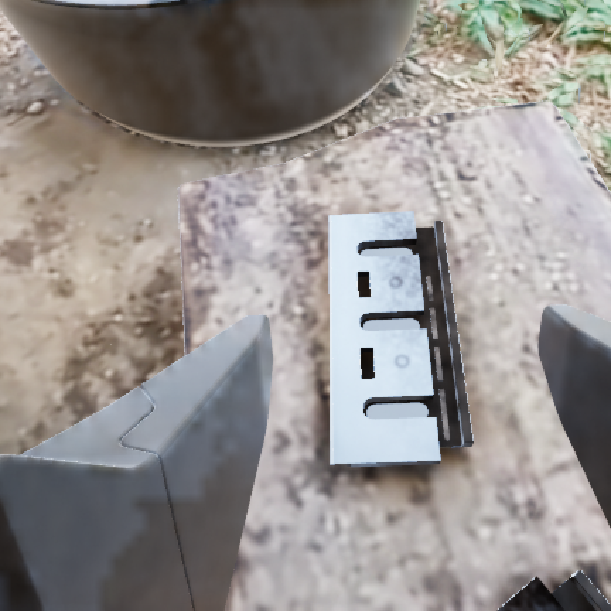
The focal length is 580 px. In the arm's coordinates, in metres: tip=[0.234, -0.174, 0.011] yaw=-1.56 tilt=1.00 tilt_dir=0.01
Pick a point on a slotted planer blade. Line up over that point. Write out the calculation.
Slotted planer blade: pixel (381, 276)
Going straight down, the gripper lands at: (394, 419)
Gap right in the image ≈ -0.002 m
Gap up in the image ≈ 0.046 m
Image right, in the arm's axes = (cos(yaw), sin(yaw)) = (cos(-1.56), sin(-1.56)) = (0.011, -1.000)
Image up, in the arm's axes = (-sin(yaw), cos(yaw)) = (1.000, 0.011)
Move = gap right × image right + gap up × image up = -0.002 × (0.011, -1.000) + 0.046 × (1.000, 0.011) = (0.046, 0.003) m
Goal = tip + move = (0.234, -0.174) + (0.046, 0.003) = (0.280, -0.171) m
Distance to move = √(0.046² + 0.003²) = 0.046 m
Lined up before moving (within 0.02 m)? 0.046 ≥ 0.02, so no
